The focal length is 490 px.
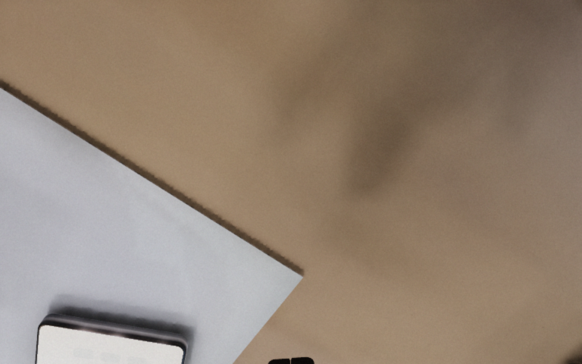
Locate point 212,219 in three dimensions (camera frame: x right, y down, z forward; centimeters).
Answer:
(-3.2, 1.5, 20.3)

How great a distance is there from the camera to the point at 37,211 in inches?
7.79

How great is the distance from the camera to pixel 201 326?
0.22 metres

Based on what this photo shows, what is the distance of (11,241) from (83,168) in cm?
4.5

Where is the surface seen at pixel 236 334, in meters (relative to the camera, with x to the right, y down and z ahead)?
(-0.024, 0.068, 0.222)

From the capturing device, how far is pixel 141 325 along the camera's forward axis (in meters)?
0.22

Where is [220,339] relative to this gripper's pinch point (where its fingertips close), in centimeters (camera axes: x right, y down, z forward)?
(-3.2, 0.2, 4.6)

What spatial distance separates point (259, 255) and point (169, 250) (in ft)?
0.12

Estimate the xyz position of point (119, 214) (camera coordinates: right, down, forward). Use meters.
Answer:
(-0.070, 0.013, 0.200)

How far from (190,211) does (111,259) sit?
4.1 centimetres

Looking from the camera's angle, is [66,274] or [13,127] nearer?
[13,127]

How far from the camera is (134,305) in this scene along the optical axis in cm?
21.5

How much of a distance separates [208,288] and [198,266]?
0.01m

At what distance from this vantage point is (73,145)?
0.621ft

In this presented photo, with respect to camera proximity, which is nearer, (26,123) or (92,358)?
(26,123)

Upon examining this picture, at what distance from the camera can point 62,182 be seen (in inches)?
7.64

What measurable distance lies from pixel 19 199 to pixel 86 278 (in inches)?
1.67

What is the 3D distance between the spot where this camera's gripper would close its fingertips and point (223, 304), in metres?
0.05

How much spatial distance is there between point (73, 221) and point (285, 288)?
9.2 cm

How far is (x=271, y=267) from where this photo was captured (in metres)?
0.21

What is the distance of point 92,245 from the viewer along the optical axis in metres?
0.20

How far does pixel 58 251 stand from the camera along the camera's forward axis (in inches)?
8.04

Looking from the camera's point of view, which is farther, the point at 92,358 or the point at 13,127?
the point at 92,358
